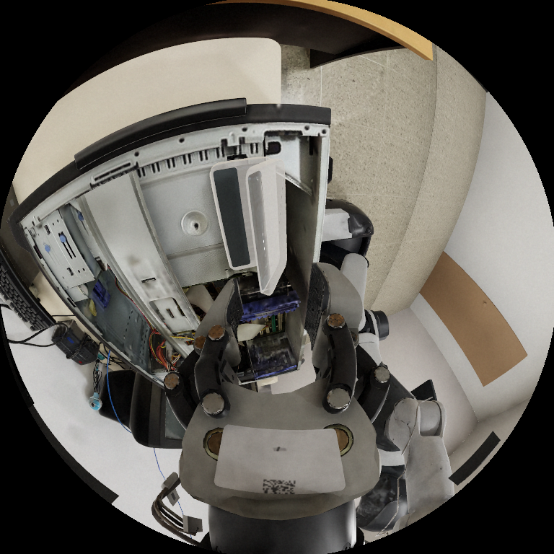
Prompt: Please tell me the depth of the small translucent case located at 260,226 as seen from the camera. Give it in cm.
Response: 14.3 centimeters

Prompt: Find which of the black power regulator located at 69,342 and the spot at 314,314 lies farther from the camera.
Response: The black power regulator located at 69,342

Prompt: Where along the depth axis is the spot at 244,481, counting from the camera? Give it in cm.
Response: 3.6 centimeters

